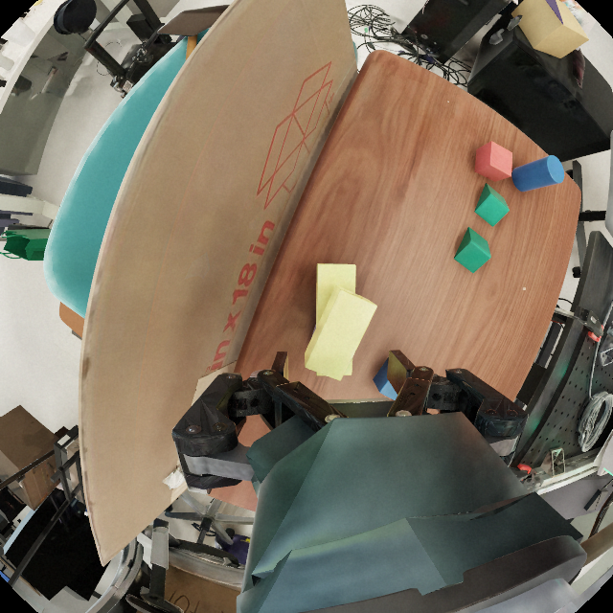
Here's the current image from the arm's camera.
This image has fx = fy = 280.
Query: Next, the distance between the green triangular block at (476, 244) and the blue cylinder at (527, 179).
Result: around 10.7 cm
Query: Assess if the surface at (248, 489) is at a larger distance from the camera than the green triangular block at (476, 244).
Result: yep
Query: Which one is closer to the lens, the surface at (240, 500) or the long yellow block at (324, 277), in this image?
Result: the long yellow block at (324, 277)
Query: Which has the larger depth value, the surface at (170, 164) or the surface at (284, 123)?
Result: the surface at (284, 123)
Query: Can you tell me whether the blue cylinder at (527, 179) or the surface at (113, 411) is closer to the camera?
Result: the surface at (113, 411)
Query: Depth reading at the surface at (330, 574)?
Result: around 2.6 cm
Query: The surface at (513, 241) — depth?
Result: around 24.9 cm
Query: Now find how far the long yellow block at (324, 277) is from the surface at (240, 500).
Result: around 31.0 cm
